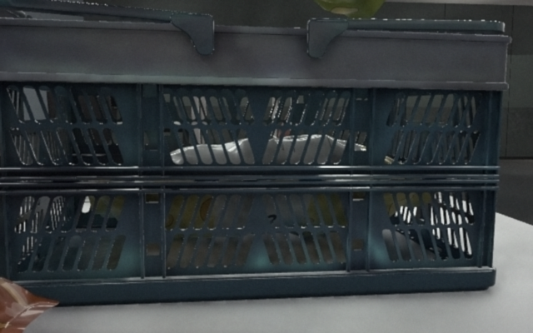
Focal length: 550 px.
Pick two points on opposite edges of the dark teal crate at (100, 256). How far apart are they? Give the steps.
Physical size ≈ 15.4 cm
Opposite edges: (255, 26), (255, 299)
Apparent size = 299 − 26 = 273 px
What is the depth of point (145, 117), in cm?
30.5
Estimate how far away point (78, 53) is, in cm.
29.0
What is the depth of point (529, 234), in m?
0.50
